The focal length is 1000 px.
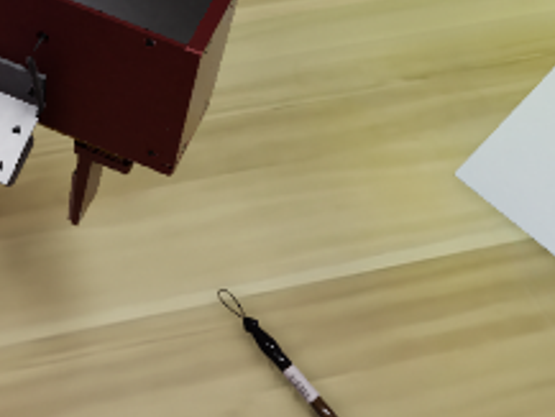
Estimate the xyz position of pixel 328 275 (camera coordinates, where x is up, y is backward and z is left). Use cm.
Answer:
(-4.0, -62.0, -2.9)

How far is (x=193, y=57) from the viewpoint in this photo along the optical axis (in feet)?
1.13

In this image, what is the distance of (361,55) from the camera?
2.279 ft

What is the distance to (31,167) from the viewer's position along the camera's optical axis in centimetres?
60.3

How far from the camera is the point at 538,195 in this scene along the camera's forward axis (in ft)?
2.21

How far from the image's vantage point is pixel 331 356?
59.8 centimetres

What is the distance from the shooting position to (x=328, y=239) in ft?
2.07

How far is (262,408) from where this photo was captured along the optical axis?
0.57m

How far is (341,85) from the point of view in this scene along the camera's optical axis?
0.68 m

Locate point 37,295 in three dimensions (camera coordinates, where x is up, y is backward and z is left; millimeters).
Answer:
(-51, -570, 139)

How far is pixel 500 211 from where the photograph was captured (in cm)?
66.4
